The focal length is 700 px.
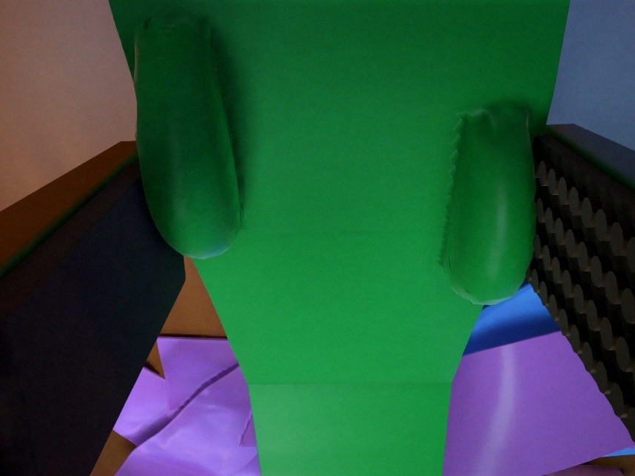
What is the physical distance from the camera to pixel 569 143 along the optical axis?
85 millimetres

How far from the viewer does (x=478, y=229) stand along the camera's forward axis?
0.089 metres

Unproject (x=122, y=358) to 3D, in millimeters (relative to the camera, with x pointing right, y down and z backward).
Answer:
(-20, 12, -72)

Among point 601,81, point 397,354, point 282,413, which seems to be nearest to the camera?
point 397,354

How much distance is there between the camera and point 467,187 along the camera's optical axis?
3.51 inches

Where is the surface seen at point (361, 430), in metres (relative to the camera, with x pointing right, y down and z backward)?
(0.011, 0.050, -0.183)

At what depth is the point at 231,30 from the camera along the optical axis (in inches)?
3.14

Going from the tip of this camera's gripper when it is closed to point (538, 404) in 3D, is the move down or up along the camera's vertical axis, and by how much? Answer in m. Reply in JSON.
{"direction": "down", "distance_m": 0.067}

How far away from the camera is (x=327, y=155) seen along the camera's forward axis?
95 millimetres

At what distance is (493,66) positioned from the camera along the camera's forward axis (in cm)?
8.5

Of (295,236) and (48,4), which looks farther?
(48,4)

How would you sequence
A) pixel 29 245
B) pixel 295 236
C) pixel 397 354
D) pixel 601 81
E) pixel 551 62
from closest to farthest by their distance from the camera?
pixel 29 245, pixel 551 62, pixel 295 236, pixel 397 354, pixel 601 81

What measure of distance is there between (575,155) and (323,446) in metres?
0.126

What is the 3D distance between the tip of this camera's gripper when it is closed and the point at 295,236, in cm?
1.1

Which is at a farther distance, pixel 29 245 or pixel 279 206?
pixel 279 206

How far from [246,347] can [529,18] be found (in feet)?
0.304

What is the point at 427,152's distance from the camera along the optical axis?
95 millimetres

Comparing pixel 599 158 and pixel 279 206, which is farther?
pixel 279 206

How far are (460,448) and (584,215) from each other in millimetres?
212

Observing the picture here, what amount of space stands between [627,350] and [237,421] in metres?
0.310

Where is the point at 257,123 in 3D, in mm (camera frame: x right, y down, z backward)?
(-8, -15, -91)

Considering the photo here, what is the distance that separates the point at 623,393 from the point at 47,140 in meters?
0.206

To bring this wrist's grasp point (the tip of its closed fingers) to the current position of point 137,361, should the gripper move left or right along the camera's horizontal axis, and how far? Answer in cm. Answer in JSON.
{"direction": "left", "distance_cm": 2.4}

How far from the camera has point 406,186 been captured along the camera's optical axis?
99 millimetres

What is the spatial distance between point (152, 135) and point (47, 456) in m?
0.037

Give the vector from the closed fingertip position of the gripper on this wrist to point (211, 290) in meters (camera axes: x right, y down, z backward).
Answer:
(-0.023, 0.014, -0.023)

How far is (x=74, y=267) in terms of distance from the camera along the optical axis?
6.0 centimetres
